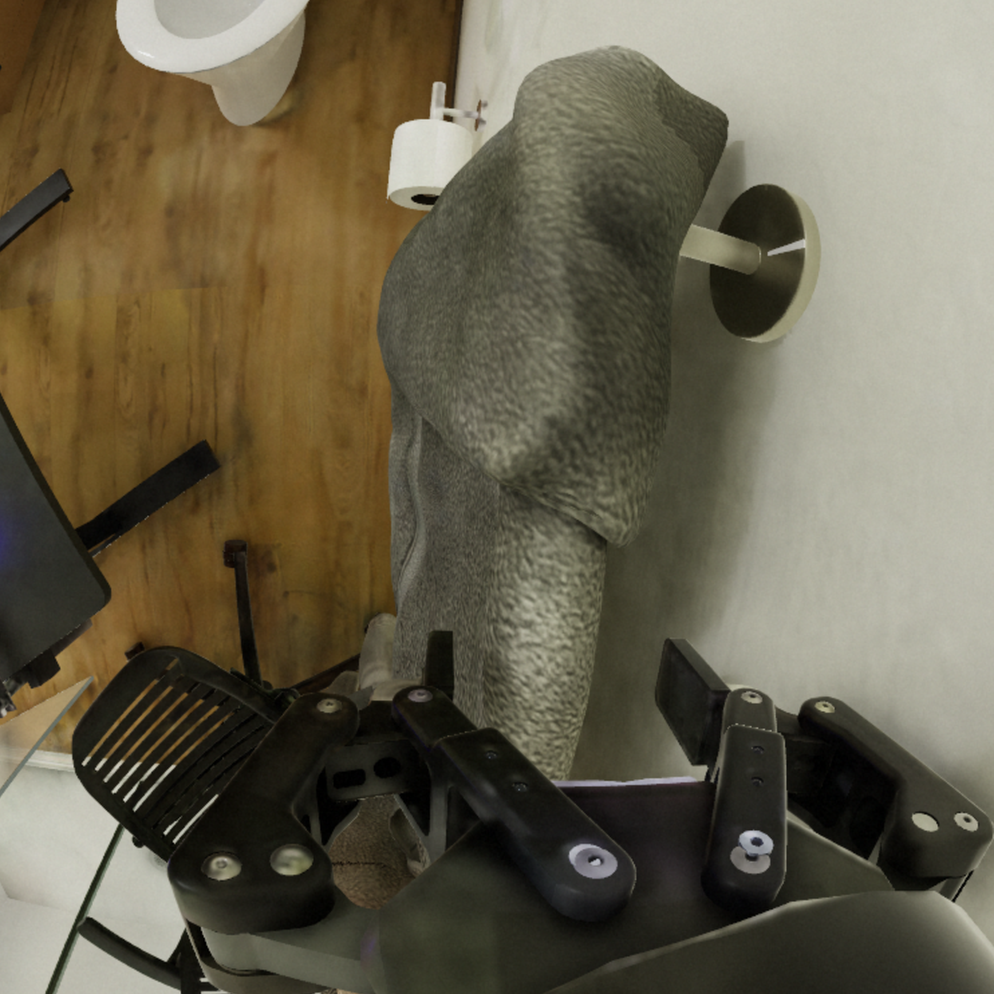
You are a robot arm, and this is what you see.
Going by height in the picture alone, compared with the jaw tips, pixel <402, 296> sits higher.
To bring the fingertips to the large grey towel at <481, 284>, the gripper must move 23 mm left, 108 mm up and 11 mm forward.
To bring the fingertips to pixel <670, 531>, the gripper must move 60 mm right, 23 mm up and 72 mm forward.
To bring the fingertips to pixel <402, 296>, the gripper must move 54 mm left, 123 mm up and 105 mm forward.
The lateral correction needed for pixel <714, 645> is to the right.
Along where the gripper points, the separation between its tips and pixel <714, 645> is 26 mm.
